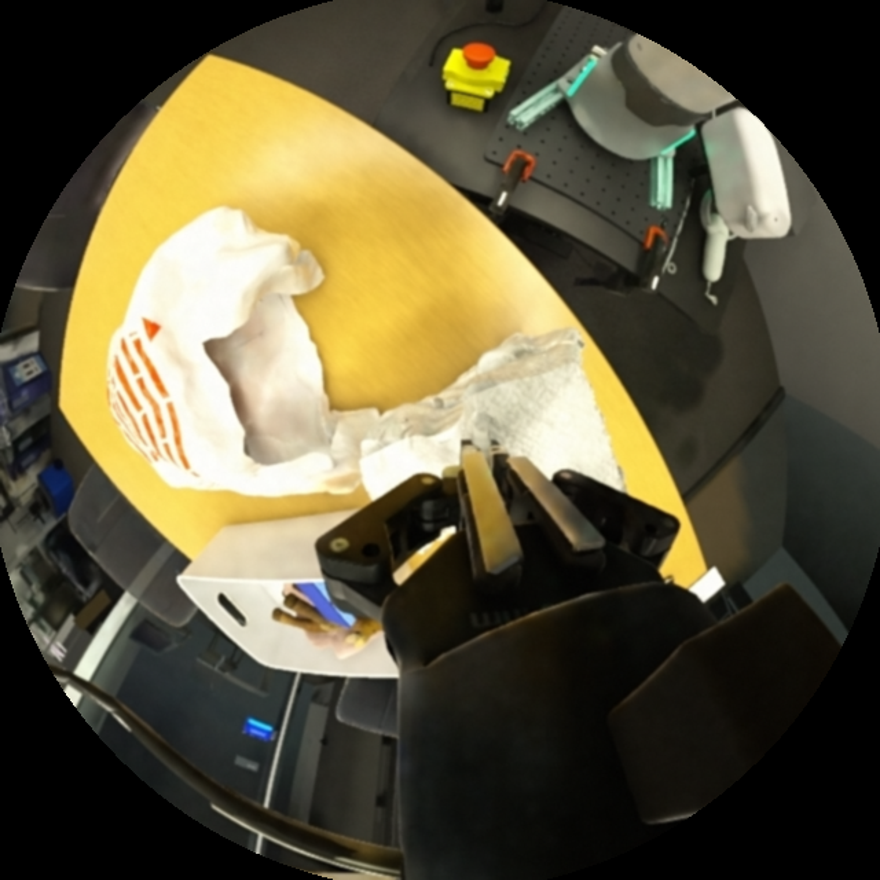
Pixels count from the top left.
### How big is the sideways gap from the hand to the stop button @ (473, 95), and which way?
Right 3.2cm.

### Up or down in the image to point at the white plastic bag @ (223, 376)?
Up.

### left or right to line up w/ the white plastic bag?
Left.

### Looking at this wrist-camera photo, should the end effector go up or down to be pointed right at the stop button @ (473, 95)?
Up.

